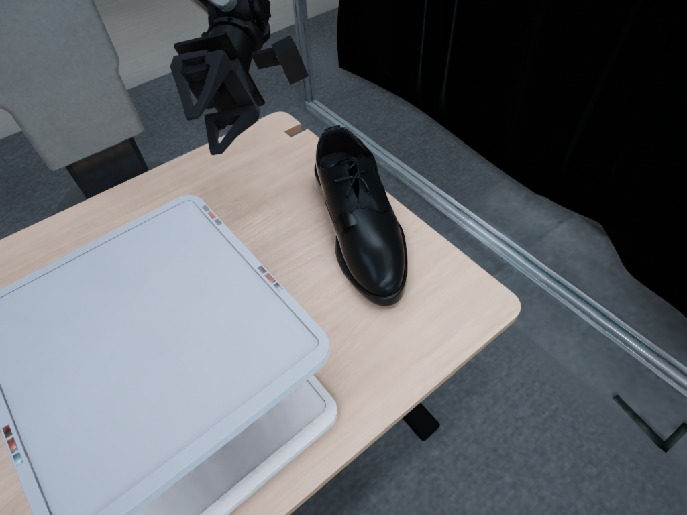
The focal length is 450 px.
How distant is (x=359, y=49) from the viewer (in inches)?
82.33

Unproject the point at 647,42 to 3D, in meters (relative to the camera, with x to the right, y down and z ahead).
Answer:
(0.769, -0.543, 1.141)

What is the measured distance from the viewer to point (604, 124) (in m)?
1.33

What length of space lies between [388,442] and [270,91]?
1.72 m

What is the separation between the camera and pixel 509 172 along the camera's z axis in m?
1.71

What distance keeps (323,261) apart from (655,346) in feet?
3.62

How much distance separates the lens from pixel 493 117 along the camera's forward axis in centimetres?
167.2

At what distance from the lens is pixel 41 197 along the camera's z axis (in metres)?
1.80

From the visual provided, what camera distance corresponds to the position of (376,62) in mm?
2048

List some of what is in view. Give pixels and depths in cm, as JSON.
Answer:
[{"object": "black leather shoe", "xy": [367, 252], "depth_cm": 60.3}]

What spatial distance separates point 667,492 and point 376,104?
5.754 feet

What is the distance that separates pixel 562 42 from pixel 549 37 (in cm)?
4.0

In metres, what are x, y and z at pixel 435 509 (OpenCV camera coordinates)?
(0.221, 0.603, 1.080)

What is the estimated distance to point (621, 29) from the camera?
1.18 meters

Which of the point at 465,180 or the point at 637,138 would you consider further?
the point at 465,180

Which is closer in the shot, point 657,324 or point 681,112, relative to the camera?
point 681,112

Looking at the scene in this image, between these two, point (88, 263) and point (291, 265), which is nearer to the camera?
point (88, 263)

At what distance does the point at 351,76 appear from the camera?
226.2cm
